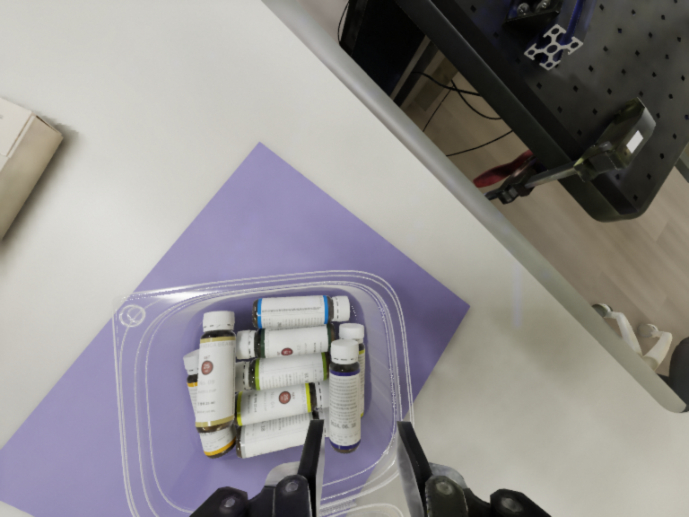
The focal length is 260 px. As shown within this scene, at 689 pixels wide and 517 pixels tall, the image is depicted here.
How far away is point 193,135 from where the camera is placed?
8.93 inches

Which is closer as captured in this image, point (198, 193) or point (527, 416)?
point (198, 193)

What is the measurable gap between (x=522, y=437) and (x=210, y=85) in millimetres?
462

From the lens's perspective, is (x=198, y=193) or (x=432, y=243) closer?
(x=198, y=193)

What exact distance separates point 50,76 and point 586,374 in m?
0.584

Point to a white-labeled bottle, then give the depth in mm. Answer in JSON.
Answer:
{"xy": [341, 443], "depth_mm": 192}

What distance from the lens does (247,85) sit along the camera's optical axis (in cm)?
23.8

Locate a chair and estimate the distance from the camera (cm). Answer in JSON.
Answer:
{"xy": [664, 339], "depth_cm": 112.4}

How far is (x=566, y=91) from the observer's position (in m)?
0.248

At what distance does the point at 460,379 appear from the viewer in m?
0.268

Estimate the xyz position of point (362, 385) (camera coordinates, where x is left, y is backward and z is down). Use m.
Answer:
(-0.016, -0.222, 0.107)

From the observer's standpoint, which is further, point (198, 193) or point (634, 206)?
point (634, 206)

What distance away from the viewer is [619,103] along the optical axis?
26.2 centimetres

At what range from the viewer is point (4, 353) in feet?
0.638

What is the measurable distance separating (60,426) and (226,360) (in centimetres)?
14.0

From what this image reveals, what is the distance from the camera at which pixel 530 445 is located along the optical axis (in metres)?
0.281

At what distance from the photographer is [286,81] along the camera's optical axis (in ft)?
0.804

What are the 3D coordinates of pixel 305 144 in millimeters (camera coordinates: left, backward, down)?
(36, -246, -107)

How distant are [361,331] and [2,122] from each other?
292mm
